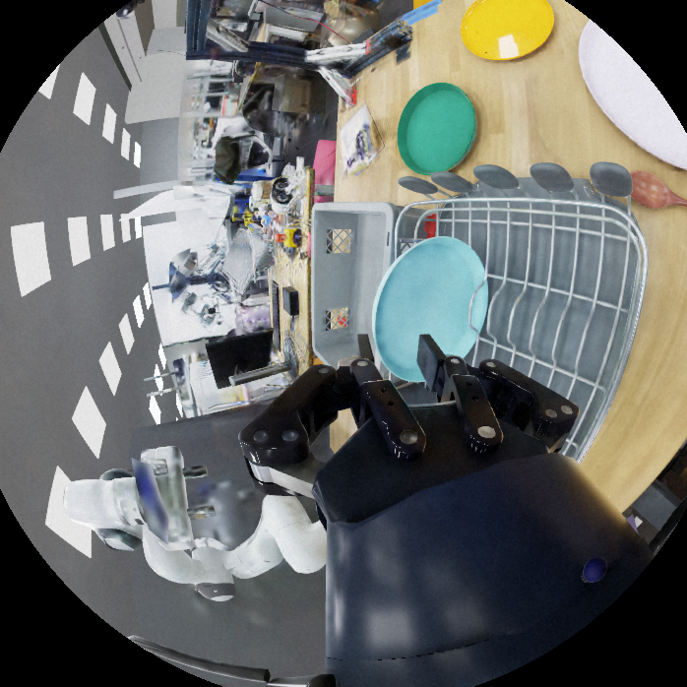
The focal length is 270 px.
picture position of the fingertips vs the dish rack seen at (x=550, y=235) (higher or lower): Lower.
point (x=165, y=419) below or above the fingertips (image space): Below.
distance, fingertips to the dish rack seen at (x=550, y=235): 26.0 cm.
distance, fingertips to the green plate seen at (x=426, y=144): 42.6 cm.
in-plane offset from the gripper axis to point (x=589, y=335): 25.1 cm right, 1.5 cm down.
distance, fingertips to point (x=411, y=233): 29.6 cm.
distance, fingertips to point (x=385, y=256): 25.1 cm.
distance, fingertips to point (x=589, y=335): 25.4 cm.
